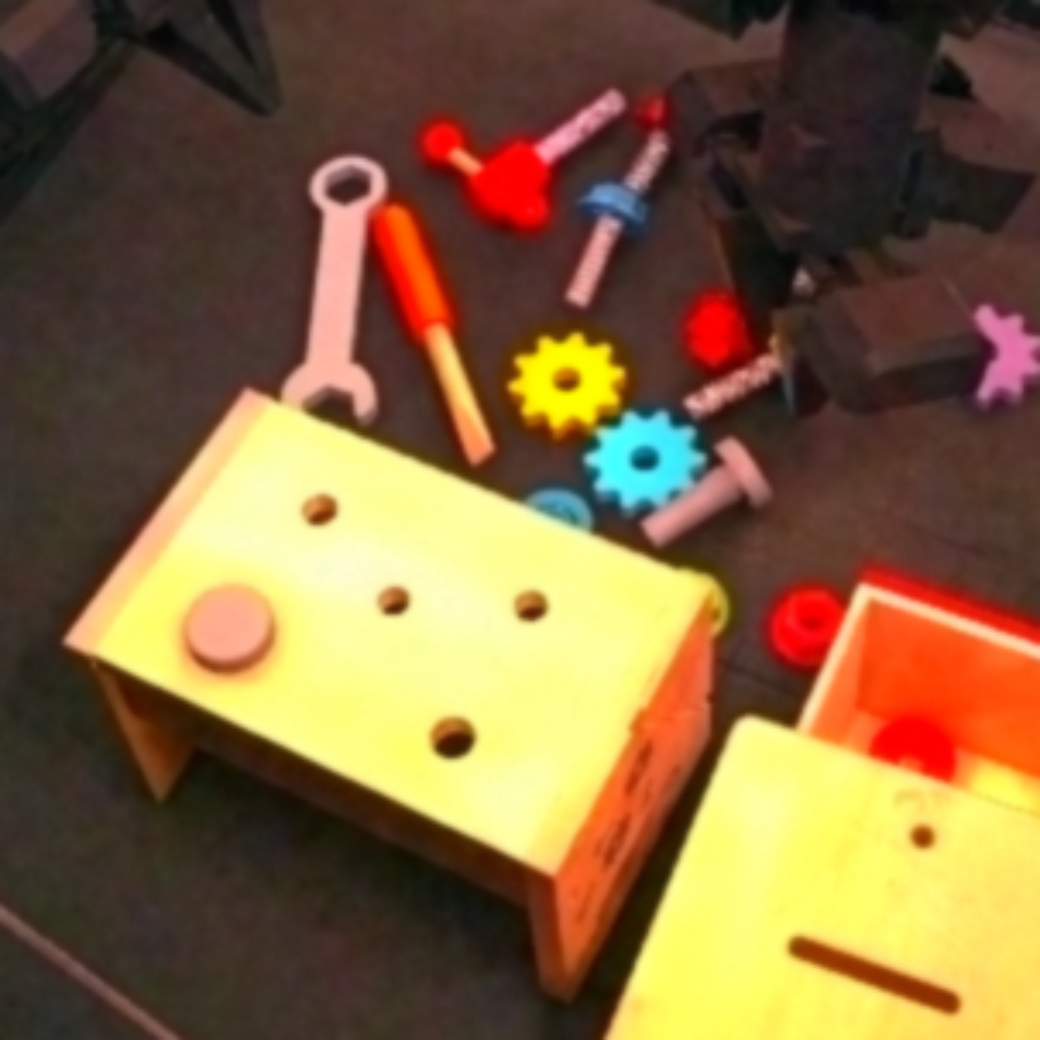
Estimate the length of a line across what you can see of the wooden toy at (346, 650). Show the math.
Real size ~ 24.0 cm
Endpoints: (132, 546), (672, 809)
Size in the image = sqrt((672 - 132)**2 + (809 - 546)**2) = 601 px
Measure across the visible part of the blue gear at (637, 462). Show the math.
Real size ~ 4.8 cm
Endpoints: (597, 478), (695, 441)
Size in the image = sqrt((695 - 597)**2 + (478 - 441)**2) = 105 px
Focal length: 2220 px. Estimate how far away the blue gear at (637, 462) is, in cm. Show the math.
Depth = focal length * real size / size in the image = 2220 * 4.8 / 105 = 101.5 cm
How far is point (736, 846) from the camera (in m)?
0.774
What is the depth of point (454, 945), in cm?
87.3
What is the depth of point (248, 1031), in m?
0.859
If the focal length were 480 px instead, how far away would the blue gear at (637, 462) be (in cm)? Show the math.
Depth = focal length * real size / size in the image = 480 * 4.8 / 105 = 21.9 cm
